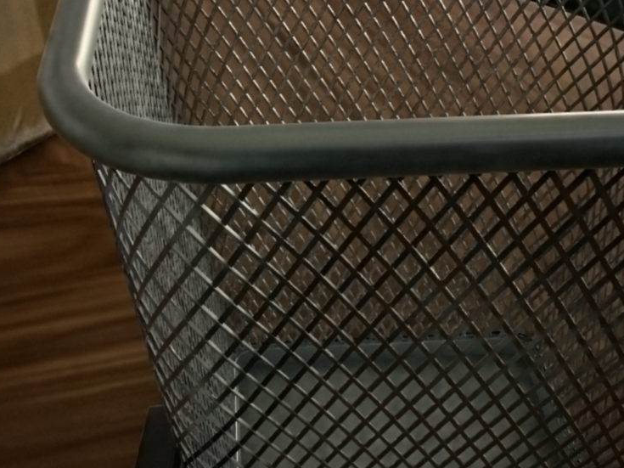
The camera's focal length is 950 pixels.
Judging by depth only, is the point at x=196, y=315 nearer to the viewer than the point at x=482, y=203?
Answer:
no
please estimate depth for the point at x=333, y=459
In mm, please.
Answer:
191 mm
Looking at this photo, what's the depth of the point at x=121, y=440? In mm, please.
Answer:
198 mm
